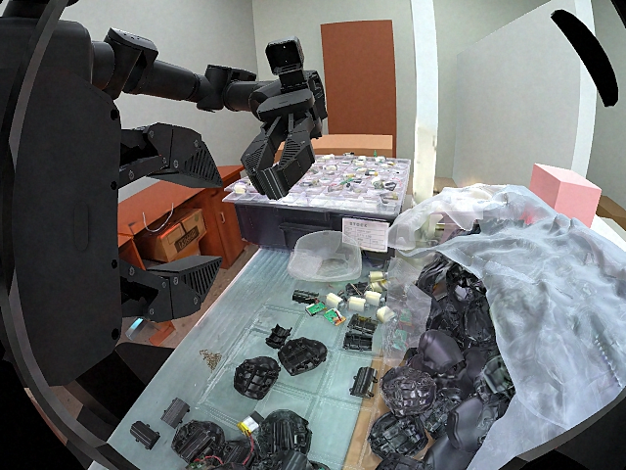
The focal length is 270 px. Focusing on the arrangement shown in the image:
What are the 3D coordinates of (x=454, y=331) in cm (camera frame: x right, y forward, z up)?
(17.2, 28.1, -11.8)

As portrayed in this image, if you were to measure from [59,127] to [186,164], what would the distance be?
0.325 ft

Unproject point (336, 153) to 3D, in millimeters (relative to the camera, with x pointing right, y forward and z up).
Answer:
(131, 1415, 446)

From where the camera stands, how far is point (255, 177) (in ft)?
0.85

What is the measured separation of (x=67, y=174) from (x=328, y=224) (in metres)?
0.43

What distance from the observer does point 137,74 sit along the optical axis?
39.3 centimetres

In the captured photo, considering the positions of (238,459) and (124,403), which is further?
(124,403)

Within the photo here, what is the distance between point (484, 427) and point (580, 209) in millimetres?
569

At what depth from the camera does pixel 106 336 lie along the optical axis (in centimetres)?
6.0

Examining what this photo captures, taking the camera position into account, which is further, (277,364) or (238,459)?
(277,364)

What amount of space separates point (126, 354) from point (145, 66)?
3.119ft

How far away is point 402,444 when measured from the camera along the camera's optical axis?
198 millimetres

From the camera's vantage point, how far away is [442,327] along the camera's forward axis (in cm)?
30.3

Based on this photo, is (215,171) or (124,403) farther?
(124,403)

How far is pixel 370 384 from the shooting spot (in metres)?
0.27

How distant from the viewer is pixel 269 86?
454 millimetres

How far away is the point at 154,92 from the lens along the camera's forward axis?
0.46m
